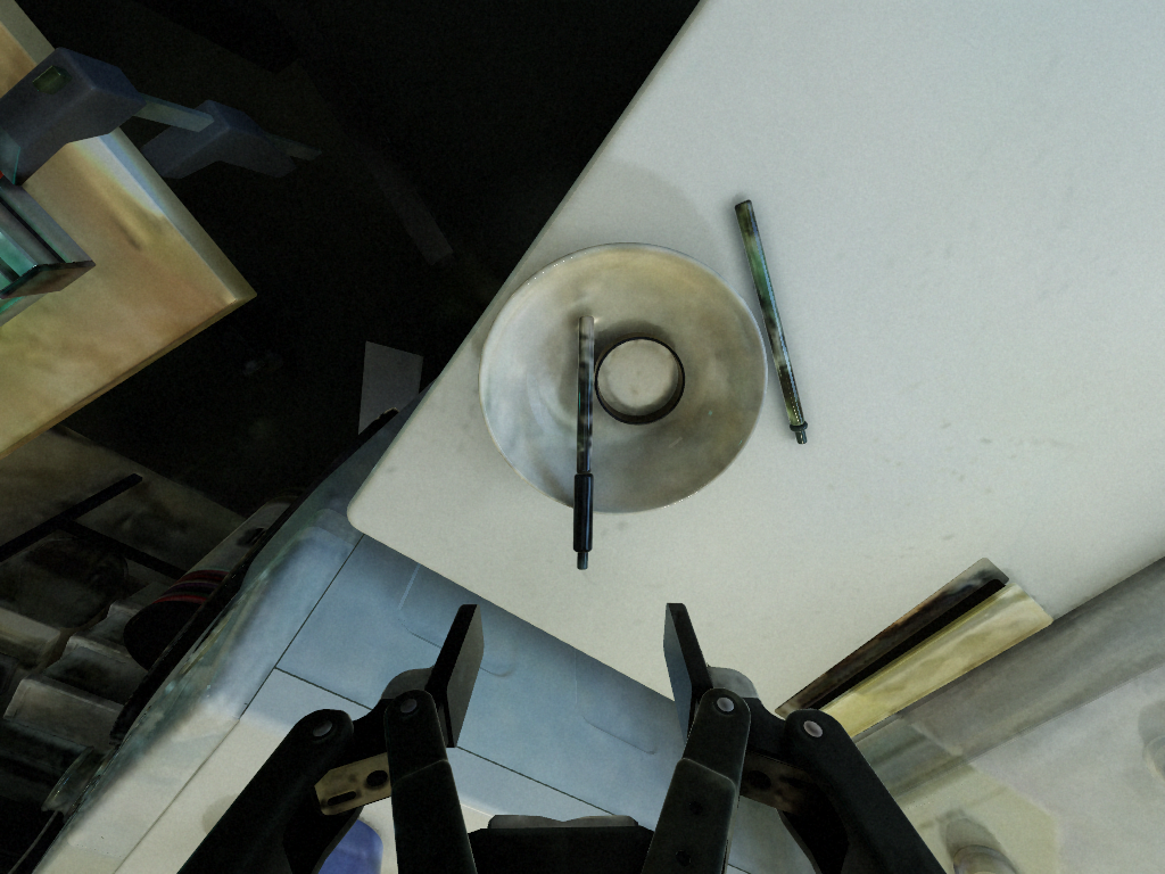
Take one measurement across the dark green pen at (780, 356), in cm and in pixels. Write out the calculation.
True size: about 14.4 cm
Edges: (741, 201), (802, 443)
Size in the image = sqrt((802 - 741)^2 + (443 - 201)^2) = 250 px
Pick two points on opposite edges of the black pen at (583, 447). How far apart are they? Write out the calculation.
True size: about 13.4 cm
Edges: (583, 569), (584, 315)
Size in the image = sqrt((584 - 583)^2 + (569 - 315)^2) = 254 px
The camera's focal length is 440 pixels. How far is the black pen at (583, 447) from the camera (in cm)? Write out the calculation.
Distance = focal length * true size / size in the image = 440 * 13.4 / 254 = 23.2 cm
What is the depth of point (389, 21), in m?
0.908
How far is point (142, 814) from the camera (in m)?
0.309
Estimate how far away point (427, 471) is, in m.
0.287
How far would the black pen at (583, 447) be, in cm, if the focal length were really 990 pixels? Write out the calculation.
Distance = focal length * true size / size in the image = 990 * 13.4 / 254 = 52.2 cm
